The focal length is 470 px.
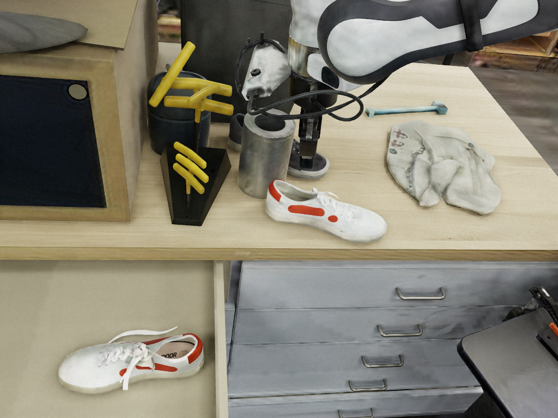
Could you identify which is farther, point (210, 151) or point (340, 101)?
point (340, 101)

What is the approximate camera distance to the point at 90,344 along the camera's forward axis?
33.92 inches

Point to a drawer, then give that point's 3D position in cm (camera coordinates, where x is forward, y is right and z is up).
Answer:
(255,327), at (104.7, -5.1, -26.3)

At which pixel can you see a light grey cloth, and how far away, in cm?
(411, 154), 112.9 cm

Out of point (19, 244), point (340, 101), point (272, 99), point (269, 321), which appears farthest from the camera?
point (340, 101)

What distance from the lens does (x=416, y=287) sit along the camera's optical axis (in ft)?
3.30

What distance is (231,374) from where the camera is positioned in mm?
1197

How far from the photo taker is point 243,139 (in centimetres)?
90.1

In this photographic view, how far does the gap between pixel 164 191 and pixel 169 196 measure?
34 mm

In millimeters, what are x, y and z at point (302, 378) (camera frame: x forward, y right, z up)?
(1256, 63, -453)

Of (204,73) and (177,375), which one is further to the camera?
(204,73)

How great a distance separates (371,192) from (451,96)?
22.76 inches

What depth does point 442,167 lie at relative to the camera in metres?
1.08

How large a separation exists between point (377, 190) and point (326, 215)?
20.7cm

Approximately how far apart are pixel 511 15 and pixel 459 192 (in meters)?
0.65

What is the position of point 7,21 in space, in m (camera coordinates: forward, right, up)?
(0.647, -0.373, 0.258)

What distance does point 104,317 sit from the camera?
906 millimetres

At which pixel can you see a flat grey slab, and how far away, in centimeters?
(14, 40), 62.1 centimeters

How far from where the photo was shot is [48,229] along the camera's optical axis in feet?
2.73

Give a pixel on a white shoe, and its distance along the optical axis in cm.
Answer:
(350, 216), 89.5 cm

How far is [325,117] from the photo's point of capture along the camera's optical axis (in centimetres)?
122.8
